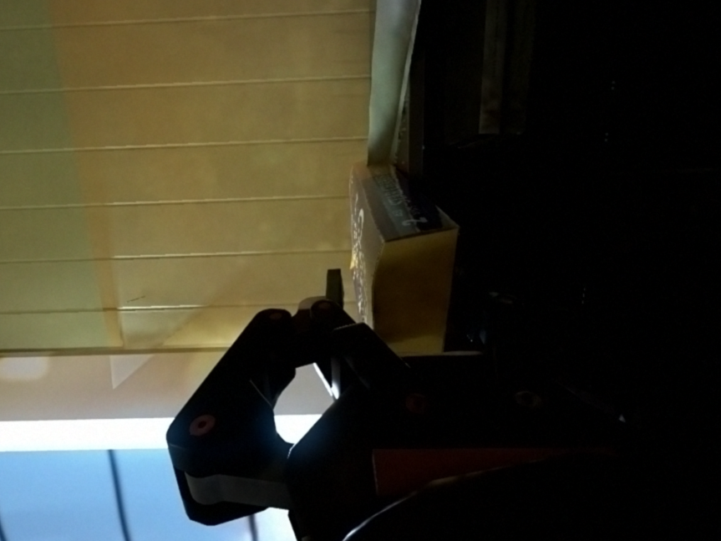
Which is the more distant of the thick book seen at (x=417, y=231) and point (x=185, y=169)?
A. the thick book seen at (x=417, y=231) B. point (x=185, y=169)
B. point (x=185, y=169)
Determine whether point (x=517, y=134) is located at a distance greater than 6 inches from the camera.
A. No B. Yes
B. Yes
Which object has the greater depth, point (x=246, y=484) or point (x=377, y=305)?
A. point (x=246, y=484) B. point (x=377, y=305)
B. point (x=377, y=305)
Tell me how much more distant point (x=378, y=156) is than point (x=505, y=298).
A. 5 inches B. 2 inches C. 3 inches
A. 5 inches
